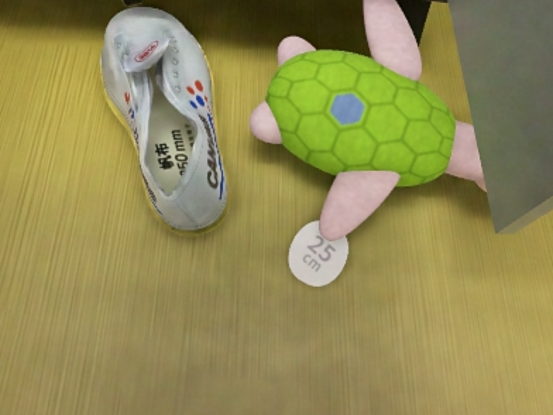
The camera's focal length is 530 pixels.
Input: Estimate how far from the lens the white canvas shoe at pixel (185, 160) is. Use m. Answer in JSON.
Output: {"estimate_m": 0.486}
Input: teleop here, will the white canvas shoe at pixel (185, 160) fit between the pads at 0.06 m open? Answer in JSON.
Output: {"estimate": false}
